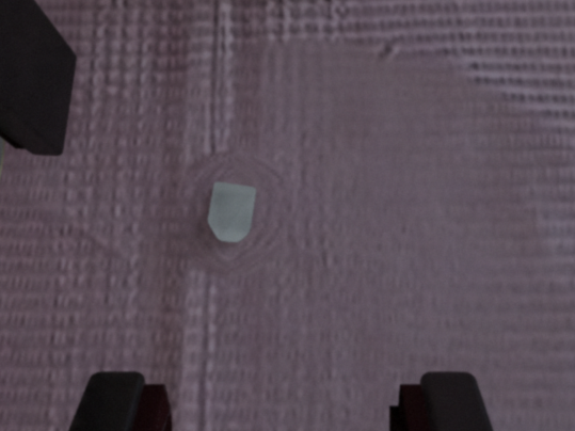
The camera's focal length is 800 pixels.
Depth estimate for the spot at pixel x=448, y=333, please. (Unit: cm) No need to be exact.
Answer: 16 centimetres
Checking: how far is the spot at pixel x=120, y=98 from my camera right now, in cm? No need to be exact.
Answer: 18 centimetres
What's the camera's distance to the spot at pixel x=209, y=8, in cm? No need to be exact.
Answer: 18 centimetres
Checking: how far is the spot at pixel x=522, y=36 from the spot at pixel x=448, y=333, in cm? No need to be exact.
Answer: 7 centimetres
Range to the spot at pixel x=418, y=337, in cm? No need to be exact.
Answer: 16 centimetres
